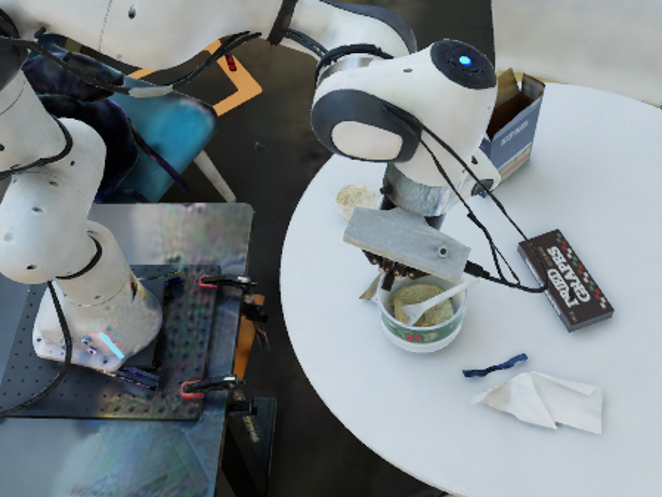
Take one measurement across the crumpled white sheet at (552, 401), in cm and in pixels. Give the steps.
Physical size: about 14.0 cm
Endpoints: (492, 387), (601, 413)
Apparent size = sqrt((601 - 492)^2 + (413 - 387)^2) = 112 px
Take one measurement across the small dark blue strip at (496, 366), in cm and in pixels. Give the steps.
Physical size: about 9.2 cm
Endpoints: (464, 376), (527, 358)
Apparent size = sqrt((527 - 464)^2 + (376 - 358)^2) = 66 px
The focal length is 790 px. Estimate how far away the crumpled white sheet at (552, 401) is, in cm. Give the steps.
Depth = focal length * physical size / apparent size = 790 * 14.0 / 112 = 98.8 cm
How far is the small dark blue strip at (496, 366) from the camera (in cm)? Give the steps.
Depth = focal length * physical size / apparent size = 790 * 9.2 / 66 = 110.1 cm
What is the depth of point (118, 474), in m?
1.26
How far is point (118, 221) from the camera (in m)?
1.55
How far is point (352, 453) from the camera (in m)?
2.15
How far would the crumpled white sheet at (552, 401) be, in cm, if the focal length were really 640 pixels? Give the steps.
Depth = focal length * physical size / apparent size = 640 * 14.0 / 112 = 80.0 cm
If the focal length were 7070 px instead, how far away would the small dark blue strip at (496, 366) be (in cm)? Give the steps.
Depth = focal length * physical size / apparent size = 7070 * 9.2 / 66 = 985.5 cm
